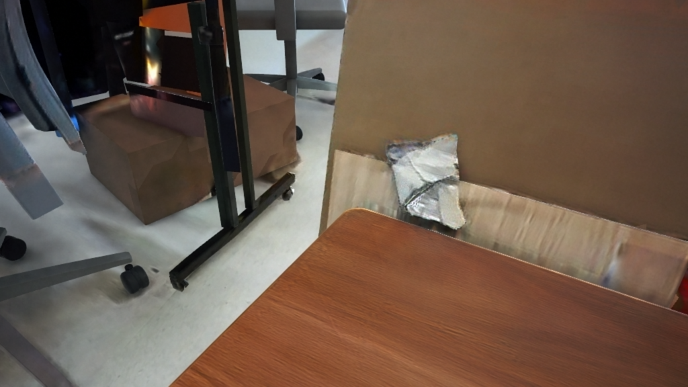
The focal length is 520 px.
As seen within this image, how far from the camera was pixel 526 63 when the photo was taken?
28.6 centimetres

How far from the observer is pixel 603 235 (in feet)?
0.95

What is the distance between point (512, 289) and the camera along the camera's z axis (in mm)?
277

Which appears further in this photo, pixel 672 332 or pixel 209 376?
pixel 672 332

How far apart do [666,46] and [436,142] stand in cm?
12.9

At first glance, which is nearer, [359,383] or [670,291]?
[359,383]

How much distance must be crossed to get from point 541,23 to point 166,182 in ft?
4.67

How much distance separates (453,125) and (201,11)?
95.9 cm

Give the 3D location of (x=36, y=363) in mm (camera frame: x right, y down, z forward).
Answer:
(-587, 325, 987)

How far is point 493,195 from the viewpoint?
0.31 metres

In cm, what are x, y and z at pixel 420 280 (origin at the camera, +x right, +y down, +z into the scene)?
(4.2, 4.8, 28.2)

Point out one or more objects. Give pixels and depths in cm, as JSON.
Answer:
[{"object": "crumpled wrapper", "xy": [443, 199], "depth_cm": 32.4}]

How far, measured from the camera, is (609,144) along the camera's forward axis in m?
0.28

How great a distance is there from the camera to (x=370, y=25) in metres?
0.33

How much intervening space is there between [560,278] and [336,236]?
0.13m

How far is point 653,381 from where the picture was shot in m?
0.23

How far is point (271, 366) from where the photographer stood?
23.4 cm
